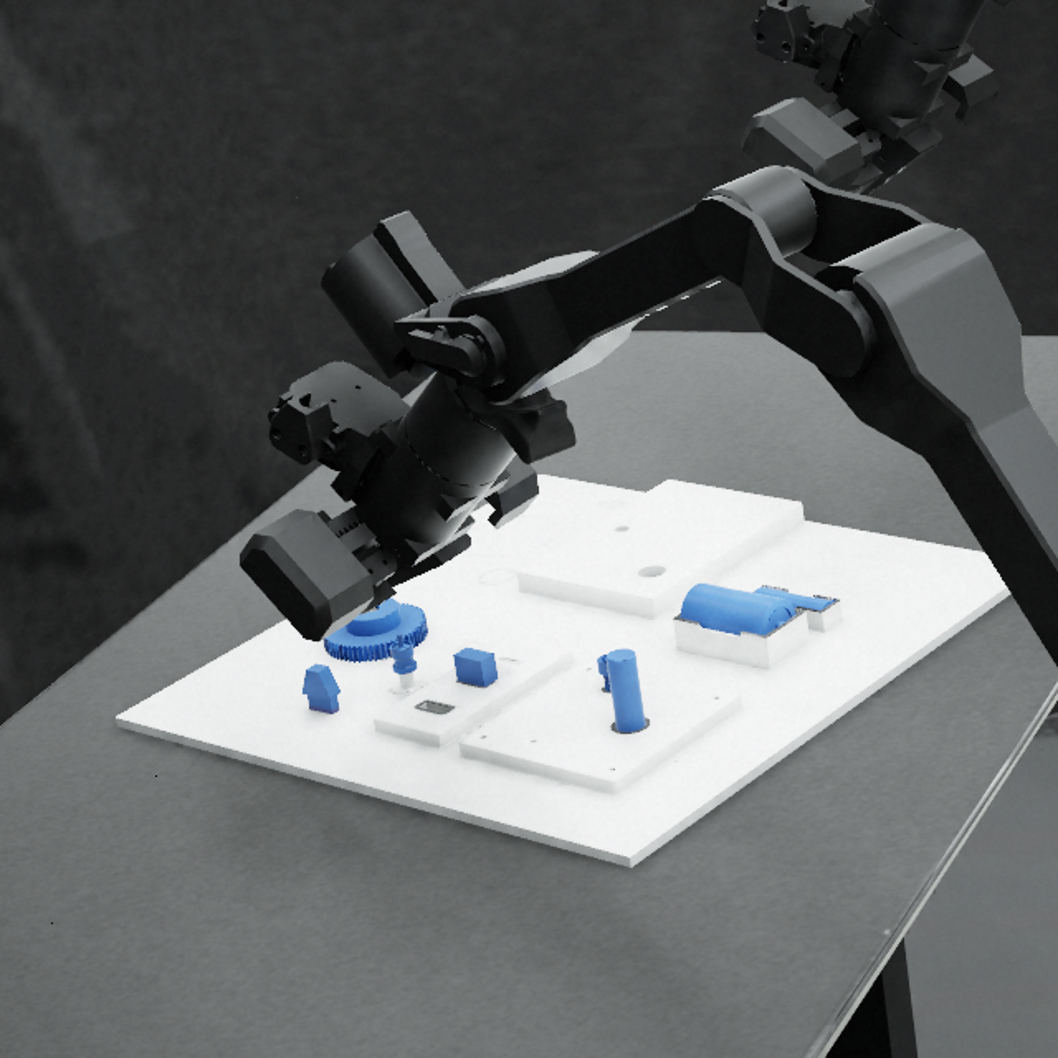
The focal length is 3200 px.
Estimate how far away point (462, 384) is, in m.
1.585
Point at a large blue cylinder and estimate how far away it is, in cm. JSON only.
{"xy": [757, 612], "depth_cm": 177.4}
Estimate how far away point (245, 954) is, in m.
1.578
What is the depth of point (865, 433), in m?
2.097
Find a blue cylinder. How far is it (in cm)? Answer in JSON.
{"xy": [630, 719], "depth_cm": 170.6}
